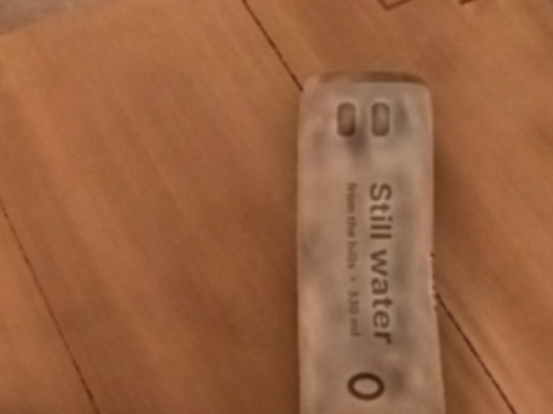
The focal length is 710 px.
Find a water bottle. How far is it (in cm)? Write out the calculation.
Position in the image: (376, 264)
Edge pixels: (298, 304), (436, 301)
Size in the image = √((436 − 298)² + (304 − 301)²) = 138 px
Real size ≈ 5.4 cm
Distance = focal length × real size ÷ size in the image = 710 × 5.4 ÷ 138 = 27.8 cm
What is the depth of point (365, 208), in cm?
28.5
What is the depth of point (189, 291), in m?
0.323
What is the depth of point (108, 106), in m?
0.355
